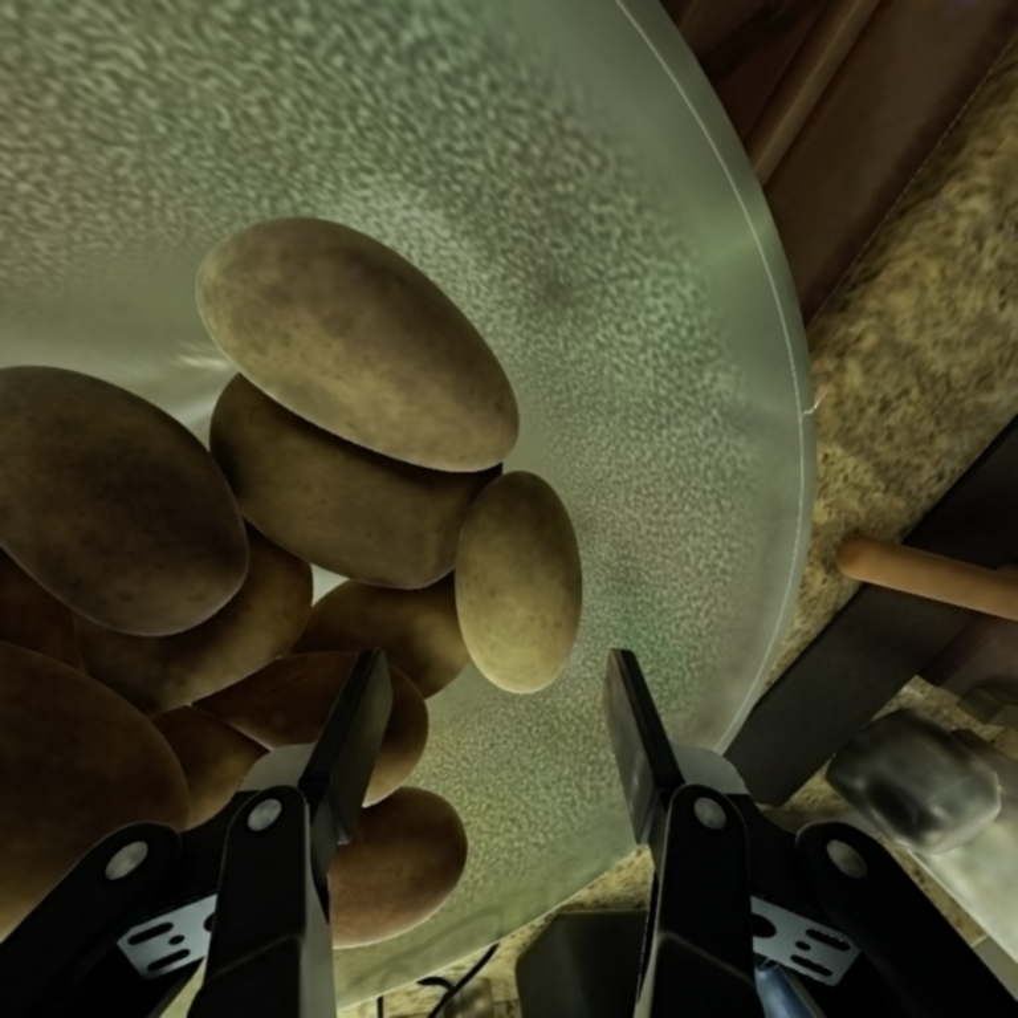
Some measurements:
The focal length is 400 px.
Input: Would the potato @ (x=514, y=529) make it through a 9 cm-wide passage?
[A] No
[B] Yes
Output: B
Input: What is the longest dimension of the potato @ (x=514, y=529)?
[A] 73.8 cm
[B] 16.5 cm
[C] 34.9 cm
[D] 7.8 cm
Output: D
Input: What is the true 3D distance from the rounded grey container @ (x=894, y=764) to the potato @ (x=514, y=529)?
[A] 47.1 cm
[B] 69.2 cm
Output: A
